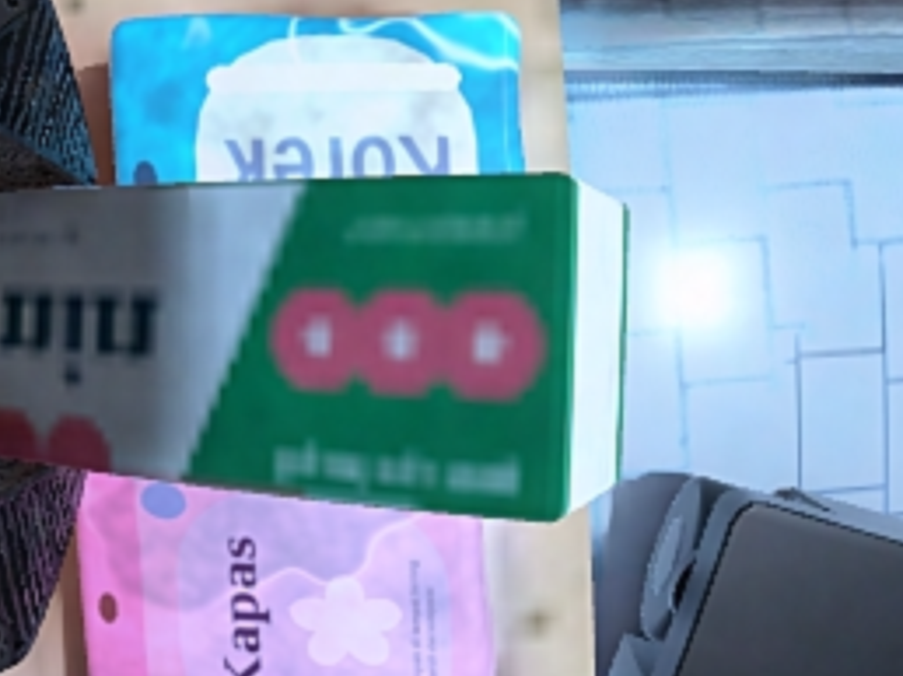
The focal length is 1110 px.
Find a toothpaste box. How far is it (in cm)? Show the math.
Position in the image: (260, 306)
Edge pixels: (162, 183), (162, 483)
Size in pixels = 483 - 183 = 300 px
Real size ≈ 4.3 cm
Distance from the camera = focal length × real size / size in pixels = 1110 × 4.3 / 300 = 15.9 cm
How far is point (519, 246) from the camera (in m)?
0.14
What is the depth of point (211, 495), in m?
0.28
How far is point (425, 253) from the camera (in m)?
0.14
